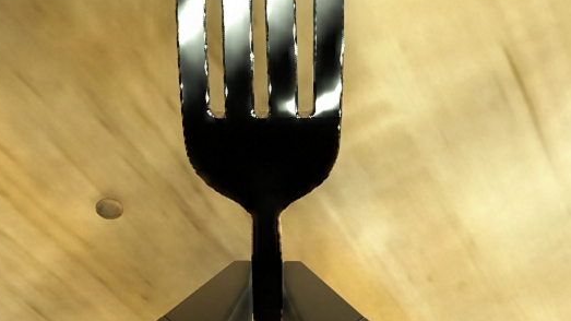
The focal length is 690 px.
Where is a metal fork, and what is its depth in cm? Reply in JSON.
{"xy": [226, 146], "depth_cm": 10.8}
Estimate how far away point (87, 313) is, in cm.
18.3
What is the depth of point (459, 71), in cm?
14.4
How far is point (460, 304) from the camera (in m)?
0.186
